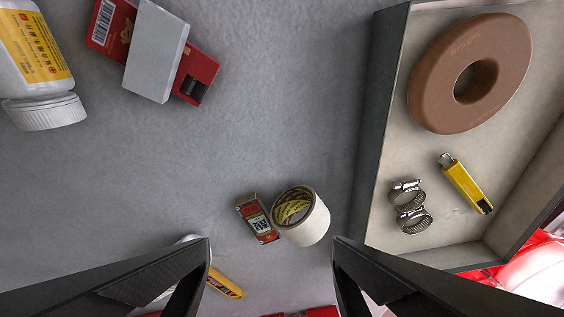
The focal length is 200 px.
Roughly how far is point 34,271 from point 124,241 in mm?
105

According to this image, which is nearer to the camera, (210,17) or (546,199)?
(210,17)

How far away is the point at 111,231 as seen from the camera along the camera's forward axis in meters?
0.205

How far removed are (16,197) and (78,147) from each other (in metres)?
0.079

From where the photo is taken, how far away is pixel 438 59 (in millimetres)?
141

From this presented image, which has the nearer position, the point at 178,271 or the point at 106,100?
the point at 178,271

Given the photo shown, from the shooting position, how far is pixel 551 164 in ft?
0.708

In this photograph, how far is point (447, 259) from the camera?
281mm

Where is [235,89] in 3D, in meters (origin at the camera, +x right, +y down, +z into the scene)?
(-0.035, -0.053, 0.154)

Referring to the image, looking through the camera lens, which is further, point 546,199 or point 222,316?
point 222,316

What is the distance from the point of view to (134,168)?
0.174 metres

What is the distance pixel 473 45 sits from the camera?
140mm

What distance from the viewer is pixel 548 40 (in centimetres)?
16.2

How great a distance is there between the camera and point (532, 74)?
174 millimetres

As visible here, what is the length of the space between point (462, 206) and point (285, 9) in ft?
0.963

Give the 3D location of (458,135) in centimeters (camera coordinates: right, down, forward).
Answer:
(16.9, -2.2, 19.5)

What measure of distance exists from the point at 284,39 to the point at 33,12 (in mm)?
136
